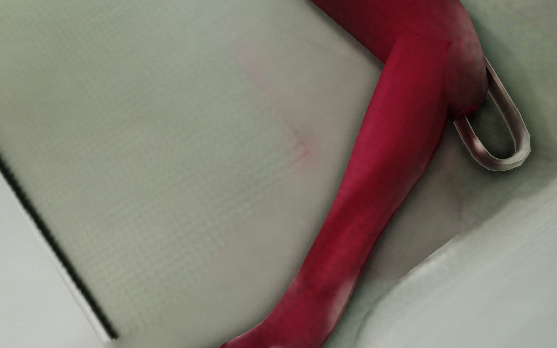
**Checking: how far is the red ribbon at x=289, y=333 from the point at x=153, y=10?**
approximately 11.5 cm

**hey which is further back, the point at x=47, y=165 or the point at x=339, y=196**
the point at x=47, y=165

**Between the point at x=82, y=272 and the red ribbon at x=289, y=333, what's closest to the camera?**
the red ribbon at x=289, y=333

**How much further away from here is the point at x=153, y=10 than the point at x=386, y=29?**
approximately 3.4 cm

